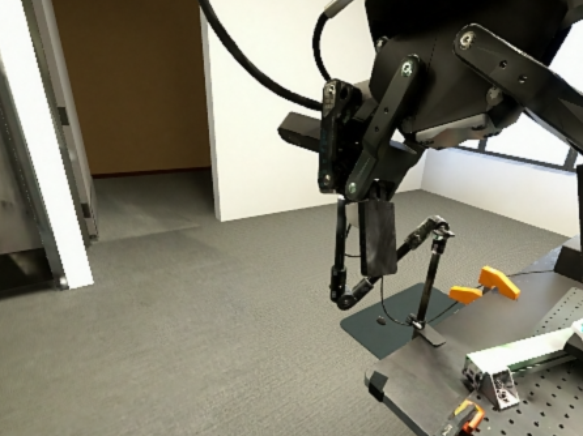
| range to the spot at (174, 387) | 57 inches |
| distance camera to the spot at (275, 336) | 67 inches |
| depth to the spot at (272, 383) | 56 inches |
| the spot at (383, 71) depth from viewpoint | 6 inches |
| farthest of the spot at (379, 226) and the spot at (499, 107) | the spot at (379, 226) |
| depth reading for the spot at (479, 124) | 4 inches |
